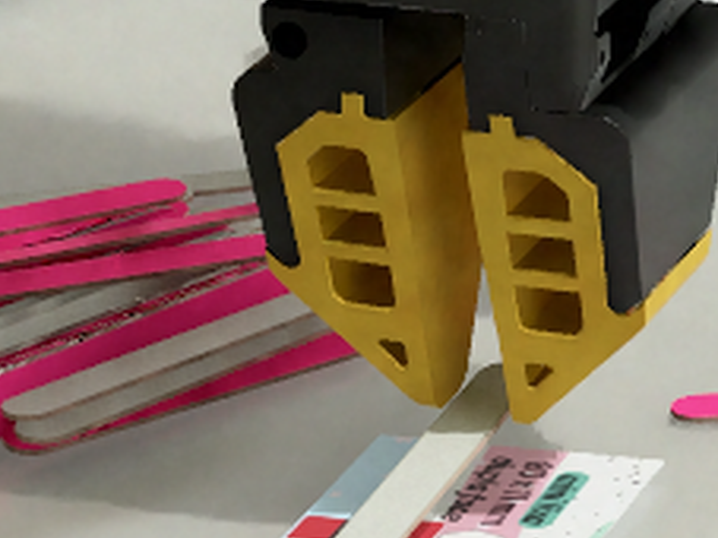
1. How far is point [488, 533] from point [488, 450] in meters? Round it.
~0.03 m
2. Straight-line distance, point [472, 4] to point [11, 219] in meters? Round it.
~0.20 m
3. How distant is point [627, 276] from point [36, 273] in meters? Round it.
~0.15 m
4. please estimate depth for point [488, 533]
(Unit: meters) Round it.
~0.82 m
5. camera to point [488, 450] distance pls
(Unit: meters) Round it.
~0.85 m
